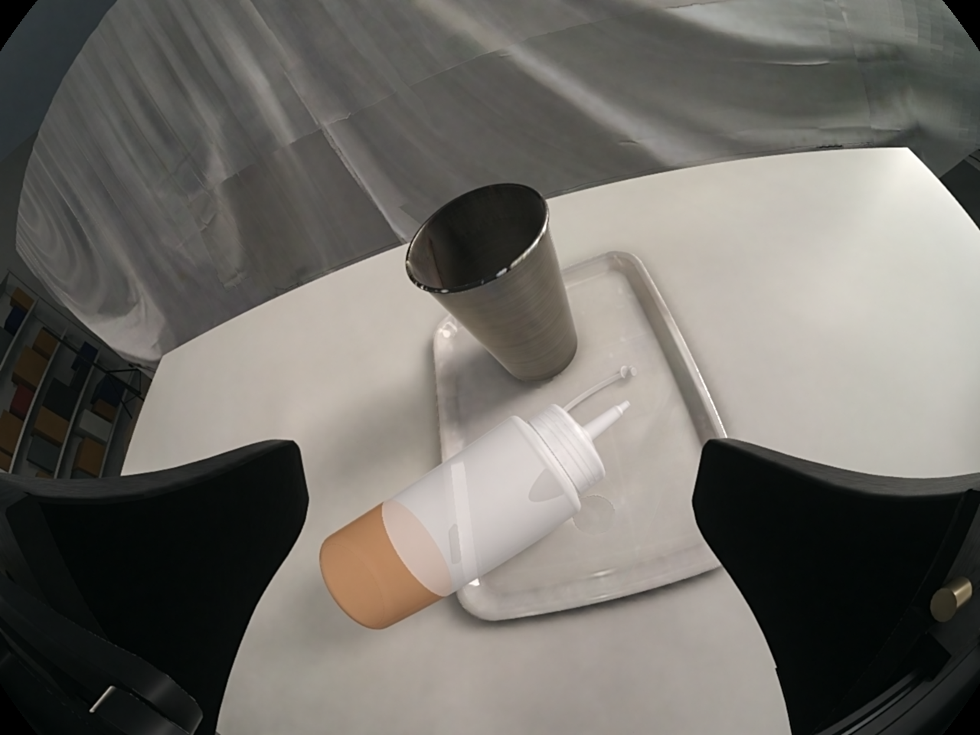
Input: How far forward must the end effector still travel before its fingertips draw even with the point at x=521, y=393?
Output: 20.3 centimeters.
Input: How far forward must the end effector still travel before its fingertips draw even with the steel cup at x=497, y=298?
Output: 12.3 centimeters.
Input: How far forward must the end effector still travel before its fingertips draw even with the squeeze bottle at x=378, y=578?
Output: 7.6 centimeters.
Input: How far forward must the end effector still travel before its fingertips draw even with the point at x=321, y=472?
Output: 23.2 centimeters.
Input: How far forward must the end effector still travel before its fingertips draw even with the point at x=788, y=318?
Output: 15.7 centimeters.
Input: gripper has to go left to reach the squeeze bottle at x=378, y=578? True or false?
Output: True.
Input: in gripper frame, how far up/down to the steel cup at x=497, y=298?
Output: 3.6 centimeters up.
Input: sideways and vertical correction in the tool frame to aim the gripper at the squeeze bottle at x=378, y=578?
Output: 6.2 centimeters left; 10.4 centimeters down.
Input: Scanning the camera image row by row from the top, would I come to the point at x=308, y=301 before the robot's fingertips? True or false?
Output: True.
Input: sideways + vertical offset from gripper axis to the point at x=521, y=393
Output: 2.0 centimeters right; 3.8 centimeters down.
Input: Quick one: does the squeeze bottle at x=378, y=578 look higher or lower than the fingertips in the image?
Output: Lower.
